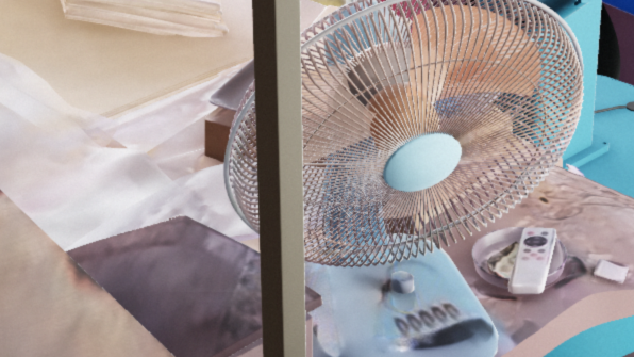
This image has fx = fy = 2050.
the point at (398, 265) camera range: 254 centimetres
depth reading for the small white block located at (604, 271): 261 centimetres
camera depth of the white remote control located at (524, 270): 258 centimetres
